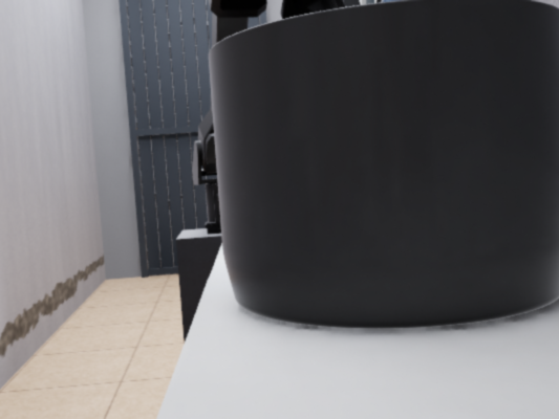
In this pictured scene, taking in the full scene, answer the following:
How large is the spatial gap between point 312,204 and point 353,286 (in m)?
0.043

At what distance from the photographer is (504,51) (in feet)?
0.972

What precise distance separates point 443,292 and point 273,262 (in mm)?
83

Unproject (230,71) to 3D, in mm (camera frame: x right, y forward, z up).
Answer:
(-26, 335, 72)

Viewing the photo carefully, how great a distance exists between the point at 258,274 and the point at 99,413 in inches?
75.34

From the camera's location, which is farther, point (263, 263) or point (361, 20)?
point (263, 263)

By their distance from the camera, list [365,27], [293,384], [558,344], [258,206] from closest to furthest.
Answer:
1. [293,384]
2. [558,344]
3. [365,27]
4. [258,206]

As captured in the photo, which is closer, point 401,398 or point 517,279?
point 401,398

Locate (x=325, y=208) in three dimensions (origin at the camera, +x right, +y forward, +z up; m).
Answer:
(0.022, 0.301, 0.000)

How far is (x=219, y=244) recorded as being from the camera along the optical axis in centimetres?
85.5

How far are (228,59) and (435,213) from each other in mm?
134

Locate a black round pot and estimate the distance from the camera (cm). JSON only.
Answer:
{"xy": [450, 178], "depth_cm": 29.1}

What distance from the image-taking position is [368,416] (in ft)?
0.667

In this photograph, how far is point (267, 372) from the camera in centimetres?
25.4

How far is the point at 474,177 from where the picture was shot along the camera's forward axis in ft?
0.962

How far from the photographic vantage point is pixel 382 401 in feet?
0.705

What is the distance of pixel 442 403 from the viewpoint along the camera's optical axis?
21.0 cm

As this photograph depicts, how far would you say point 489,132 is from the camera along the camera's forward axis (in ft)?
0.966
